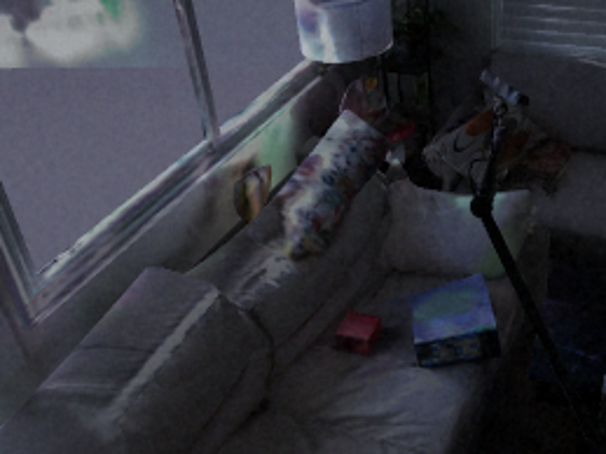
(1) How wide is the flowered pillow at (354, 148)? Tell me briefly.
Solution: Around 0.21 m across.
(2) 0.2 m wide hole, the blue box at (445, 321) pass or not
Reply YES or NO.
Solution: NO
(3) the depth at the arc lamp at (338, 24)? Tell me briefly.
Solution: About 2.93 m from the camera.
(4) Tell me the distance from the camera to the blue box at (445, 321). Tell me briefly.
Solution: It's about 2.61 m away.
